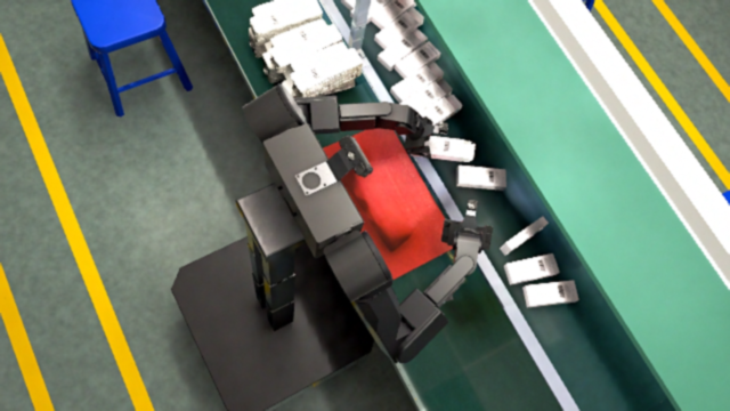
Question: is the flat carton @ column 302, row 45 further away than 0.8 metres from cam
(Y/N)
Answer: Y

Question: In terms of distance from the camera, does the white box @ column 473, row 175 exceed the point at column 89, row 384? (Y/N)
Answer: N

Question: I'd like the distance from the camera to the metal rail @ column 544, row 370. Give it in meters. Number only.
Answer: 1.89

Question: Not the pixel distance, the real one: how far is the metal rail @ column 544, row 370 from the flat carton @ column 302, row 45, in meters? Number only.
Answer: 1.23

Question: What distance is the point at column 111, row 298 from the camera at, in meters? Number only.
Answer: 2.57

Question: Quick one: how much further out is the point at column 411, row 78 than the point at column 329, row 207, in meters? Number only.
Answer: 0.80

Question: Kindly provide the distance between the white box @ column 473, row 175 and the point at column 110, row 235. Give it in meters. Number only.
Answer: 1.53

